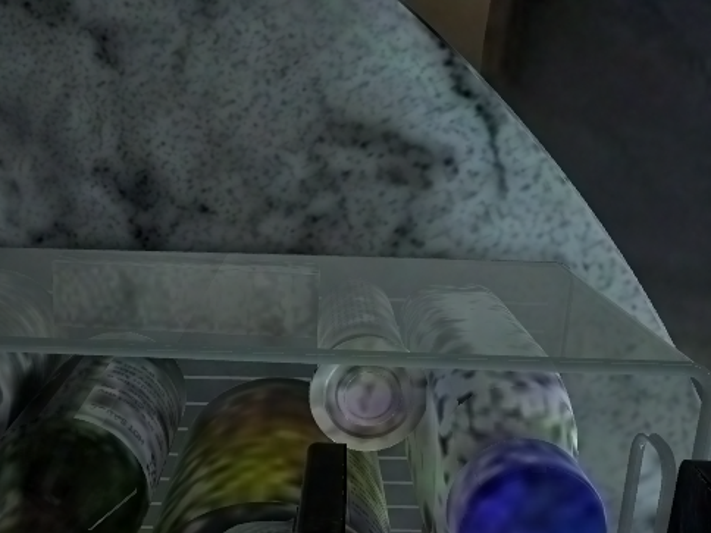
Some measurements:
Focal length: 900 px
**By how much, and which way, is the spot at pixel (24, 240) off to the side of the gripper?**
Estimate: 14.9 cm left.

**Does the hand have to go higher or lower in its camera image to point at the spot at pixel (476, 504)?**
Down, in its own frame.

**Robot, how far up or down in your own frame do you need to shift to line up with the spot at pixel (24, 240)?**
It's 1.4 cm up.

**How much further along its pointing direction must the tool tip go to reach the level of the spot at pixel (476, 504)?**
Approximately 4.4 cm.

